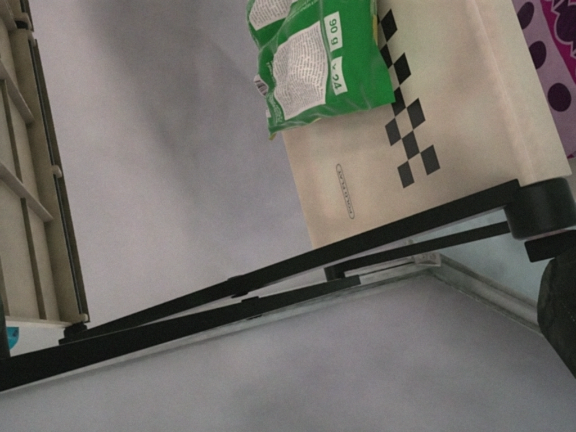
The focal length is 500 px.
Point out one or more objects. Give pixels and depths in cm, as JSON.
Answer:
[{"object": "green candy bag", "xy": [305, 47], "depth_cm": 28.7}]

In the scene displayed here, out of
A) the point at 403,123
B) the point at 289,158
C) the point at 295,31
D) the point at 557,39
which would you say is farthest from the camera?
the point at 289,158

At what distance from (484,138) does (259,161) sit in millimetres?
482

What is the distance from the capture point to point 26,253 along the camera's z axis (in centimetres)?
28.1

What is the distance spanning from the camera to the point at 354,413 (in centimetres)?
49.9

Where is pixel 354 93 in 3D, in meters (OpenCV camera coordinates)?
(0.033, -0.062, 0.251)

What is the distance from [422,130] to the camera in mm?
245

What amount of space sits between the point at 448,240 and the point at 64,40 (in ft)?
1.545

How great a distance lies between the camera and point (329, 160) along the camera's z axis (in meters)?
0.353

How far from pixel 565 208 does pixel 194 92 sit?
1.677ft

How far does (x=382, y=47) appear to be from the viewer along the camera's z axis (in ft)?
0.868

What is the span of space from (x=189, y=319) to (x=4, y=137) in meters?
0.169

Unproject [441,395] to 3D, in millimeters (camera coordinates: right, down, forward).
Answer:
(157, 182, 507)

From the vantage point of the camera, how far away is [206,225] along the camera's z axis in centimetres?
66.8

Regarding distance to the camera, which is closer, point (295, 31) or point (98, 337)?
point (98, 337)

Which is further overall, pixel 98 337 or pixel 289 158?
pixel 289 158

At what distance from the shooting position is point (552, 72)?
1.090 feet

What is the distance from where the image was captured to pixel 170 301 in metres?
0.287
